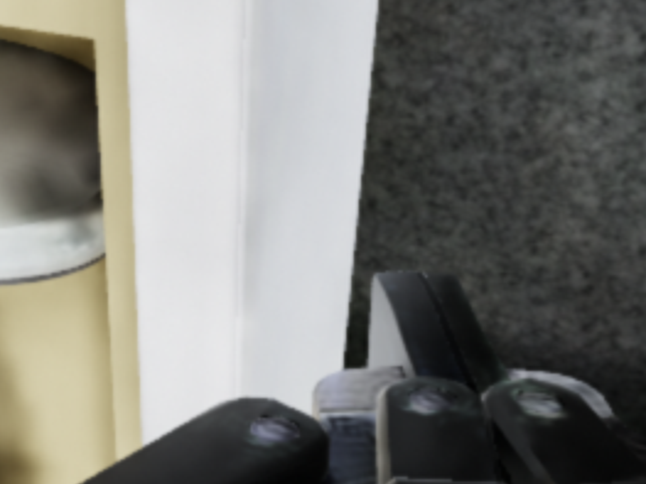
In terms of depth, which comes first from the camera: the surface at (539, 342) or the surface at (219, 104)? The surface at (219, 104)
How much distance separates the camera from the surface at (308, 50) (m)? 0.214 m
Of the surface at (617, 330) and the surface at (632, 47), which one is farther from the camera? The surface at (617, 330)
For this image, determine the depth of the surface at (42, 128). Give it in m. 0.289 m
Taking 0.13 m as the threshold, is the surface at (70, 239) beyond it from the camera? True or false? True
